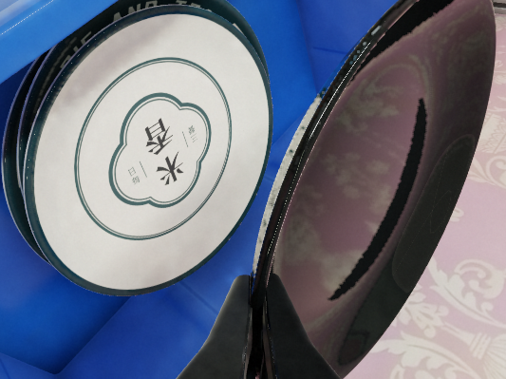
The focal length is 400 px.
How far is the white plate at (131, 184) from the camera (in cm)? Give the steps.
Real span ~ 17.3 cm
Edges: (80, 286), (216, 14)
Span in the image = sqrt((216 - 80)**2 + (286 - 14)**2) = 304 px
Depth = focal length * real span / span in the image = 400 * 17.3 / 304 = 22.8 cm
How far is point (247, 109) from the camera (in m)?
0.29
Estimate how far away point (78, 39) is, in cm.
18.6
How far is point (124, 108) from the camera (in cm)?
22.3
